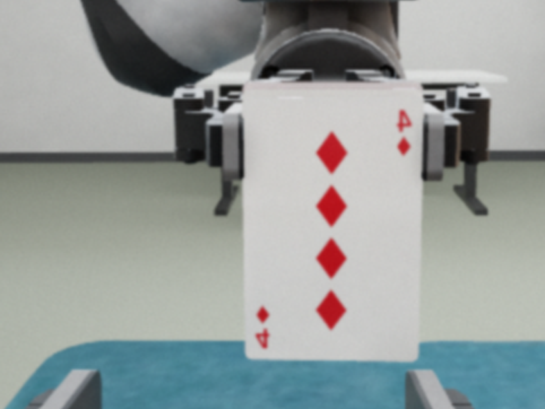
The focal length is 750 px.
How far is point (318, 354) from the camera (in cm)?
24.6
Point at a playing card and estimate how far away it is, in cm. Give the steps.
Location: (327, 207)
Edge pixels: (333, 97), (333, 360)
Size in the image = 360 - 97 = 263 px
True size ≈ 8.7 cm
Depth = focal length * true size / size in the image = 750 * 8.7 / 263 = 24.8 cm
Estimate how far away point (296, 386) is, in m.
0.584
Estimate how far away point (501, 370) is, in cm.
60.8
